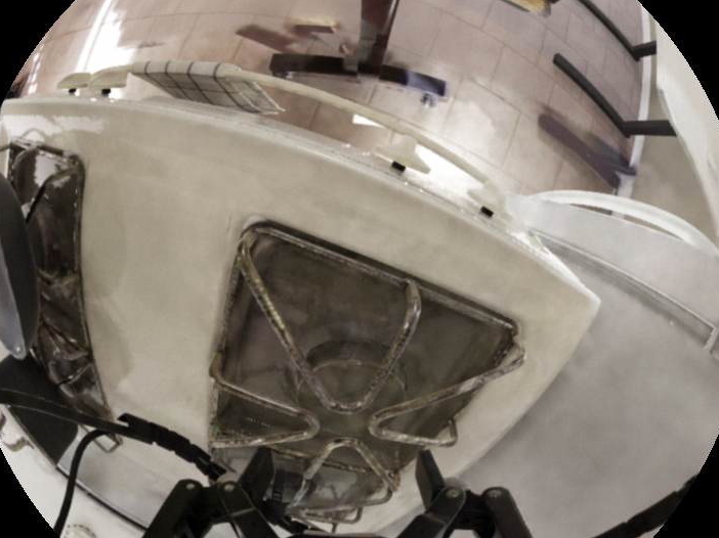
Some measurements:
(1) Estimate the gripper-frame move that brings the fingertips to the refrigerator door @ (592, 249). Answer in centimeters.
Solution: Measured from the fingertips in the end effector's frame, the refrigerator door @ (592, 249) lies 27.2 cm to the right, 14.2 cm up and 7.6 cm forward.
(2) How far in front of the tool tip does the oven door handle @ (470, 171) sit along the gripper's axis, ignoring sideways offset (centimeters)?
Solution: The oven door handle @ (470, 171) is 11.7 cm ahead.
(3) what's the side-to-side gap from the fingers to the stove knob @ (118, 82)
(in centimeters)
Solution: Estimate: 25.1 cm to the left.
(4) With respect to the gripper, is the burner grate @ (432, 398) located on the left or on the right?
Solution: Easy: right.
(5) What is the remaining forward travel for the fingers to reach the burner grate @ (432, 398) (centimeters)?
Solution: The burner grate @ (432, 398): 2.1 cm.
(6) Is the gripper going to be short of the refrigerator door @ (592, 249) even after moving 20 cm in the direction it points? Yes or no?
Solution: no
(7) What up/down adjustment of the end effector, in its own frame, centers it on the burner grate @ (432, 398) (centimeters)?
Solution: The gripper's vertical error to the burner grate @ (432, 398), expressed in its own frame, is 2.8 cm up.
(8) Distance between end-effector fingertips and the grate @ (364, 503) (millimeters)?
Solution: Around 178 mm, I'd say.
